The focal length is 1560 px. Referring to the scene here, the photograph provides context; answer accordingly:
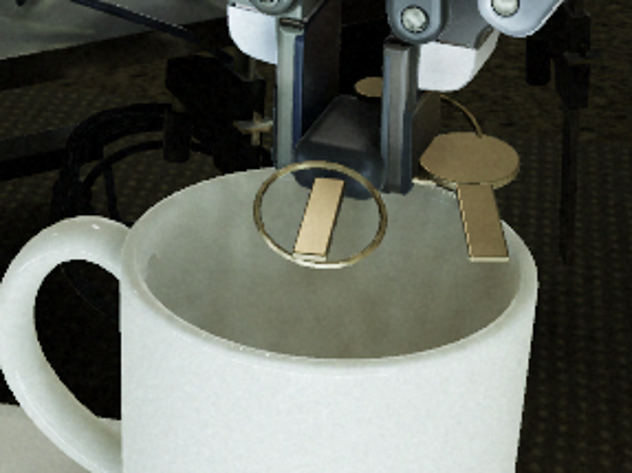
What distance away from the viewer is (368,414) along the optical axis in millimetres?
310

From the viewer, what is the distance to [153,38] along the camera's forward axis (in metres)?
0.85

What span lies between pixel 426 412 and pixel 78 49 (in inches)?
21.86

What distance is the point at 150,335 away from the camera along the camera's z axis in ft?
1.06

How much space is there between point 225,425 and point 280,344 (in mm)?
88

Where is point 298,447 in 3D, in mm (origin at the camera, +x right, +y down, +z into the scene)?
(-4, 42, 313)

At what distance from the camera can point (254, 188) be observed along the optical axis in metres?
0.38

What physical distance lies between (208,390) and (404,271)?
88 mm

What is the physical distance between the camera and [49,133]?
2.21 metres

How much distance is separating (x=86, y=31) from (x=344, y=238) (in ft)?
1.61

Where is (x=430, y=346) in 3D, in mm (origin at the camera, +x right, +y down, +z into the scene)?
(28, 27, 392)

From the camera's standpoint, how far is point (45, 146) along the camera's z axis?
2.17 meters

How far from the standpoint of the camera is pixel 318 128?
1.107ft

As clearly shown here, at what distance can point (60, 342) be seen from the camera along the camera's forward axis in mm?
1941
